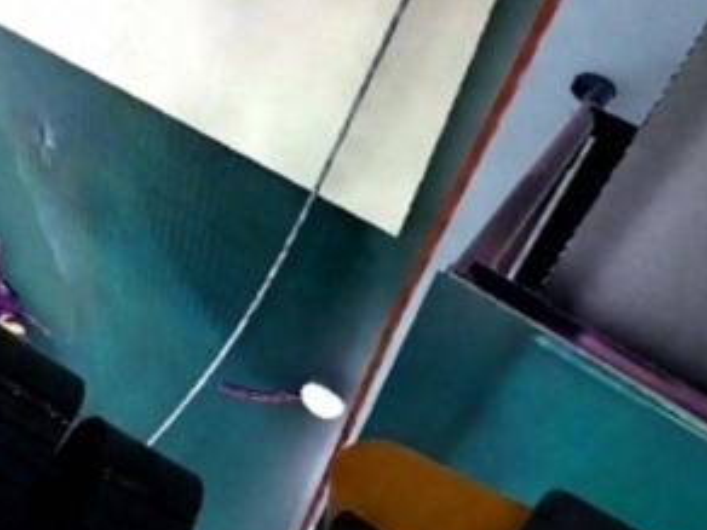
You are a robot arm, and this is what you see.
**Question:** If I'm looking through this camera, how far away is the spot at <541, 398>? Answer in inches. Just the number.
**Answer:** 21.8

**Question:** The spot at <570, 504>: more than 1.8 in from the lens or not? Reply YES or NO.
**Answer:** YES.

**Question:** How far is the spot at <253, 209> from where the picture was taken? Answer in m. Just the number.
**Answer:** 0.123

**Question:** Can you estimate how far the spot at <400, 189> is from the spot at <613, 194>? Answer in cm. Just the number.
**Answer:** 42.3

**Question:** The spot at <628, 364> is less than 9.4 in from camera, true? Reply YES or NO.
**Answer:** NO.

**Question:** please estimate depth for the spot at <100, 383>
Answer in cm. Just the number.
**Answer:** 18.4

